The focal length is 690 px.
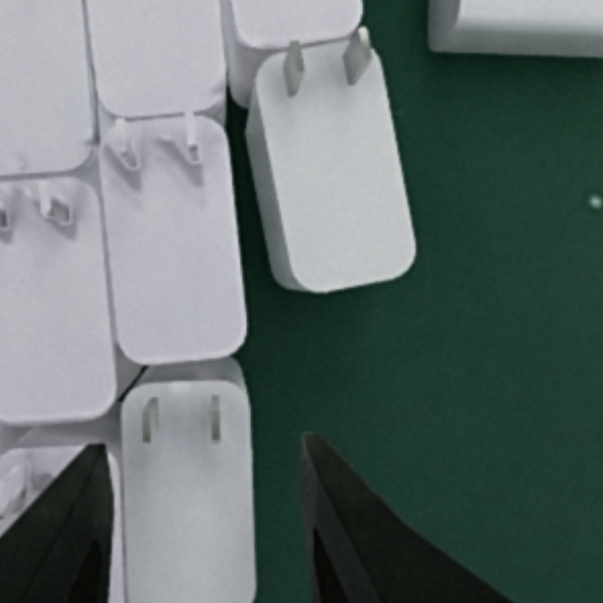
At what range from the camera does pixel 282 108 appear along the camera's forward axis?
142 mm

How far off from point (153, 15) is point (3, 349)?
0.247 feet

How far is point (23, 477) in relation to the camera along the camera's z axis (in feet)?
0.444

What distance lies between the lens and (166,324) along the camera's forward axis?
0.141 m

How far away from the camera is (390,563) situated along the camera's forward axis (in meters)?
0.073

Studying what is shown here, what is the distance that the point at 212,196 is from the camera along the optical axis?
0.462 feet

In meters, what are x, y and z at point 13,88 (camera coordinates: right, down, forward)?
(-0.059, -0.044, 0.135)

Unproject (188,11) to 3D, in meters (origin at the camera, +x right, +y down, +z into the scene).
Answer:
(-0.024, -0.060, 0.139)

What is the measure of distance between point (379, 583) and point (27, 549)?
39mm

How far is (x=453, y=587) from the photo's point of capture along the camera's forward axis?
0.069m

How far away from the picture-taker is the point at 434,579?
0.070 metres

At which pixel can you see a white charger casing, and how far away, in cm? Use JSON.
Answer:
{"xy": [182, 536], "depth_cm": 14.2}

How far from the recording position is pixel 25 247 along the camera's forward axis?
0.448 feet
